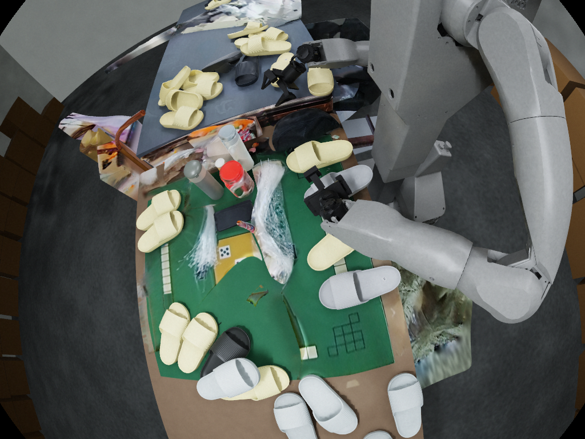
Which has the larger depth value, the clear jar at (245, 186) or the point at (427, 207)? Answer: the point at (427, 207)
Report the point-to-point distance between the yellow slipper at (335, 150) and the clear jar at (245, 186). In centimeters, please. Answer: approx. 36.1 centimetres
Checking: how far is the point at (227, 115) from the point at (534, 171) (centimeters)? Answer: approx. 100.3 centimetres
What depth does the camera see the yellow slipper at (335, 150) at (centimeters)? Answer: approx. 86.5 centimetres
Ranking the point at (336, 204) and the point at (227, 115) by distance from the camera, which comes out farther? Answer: the point at (227, 115)
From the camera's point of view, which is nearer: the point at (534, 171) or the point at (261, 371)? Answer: the point at (534, 171)
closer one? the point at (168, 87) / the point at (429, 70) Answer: the point at (429, 70)
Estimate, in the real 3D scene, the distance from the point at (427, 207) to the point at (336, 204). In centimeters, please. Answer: approx. 81.5 centimetres
